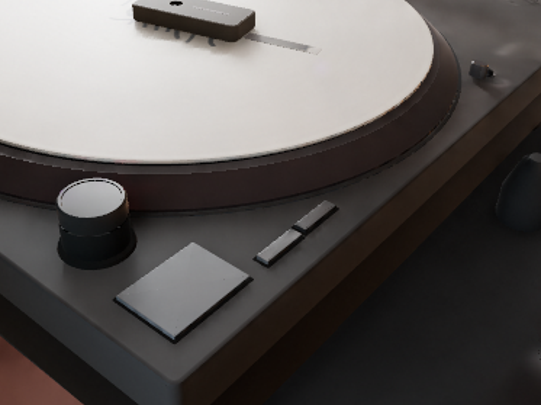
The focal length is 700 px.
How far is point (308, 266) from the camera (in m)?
0.260
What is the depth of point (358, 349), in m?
0.356
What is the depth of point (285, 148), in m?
0.300
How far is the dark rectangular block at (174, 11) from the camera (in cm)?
40.6
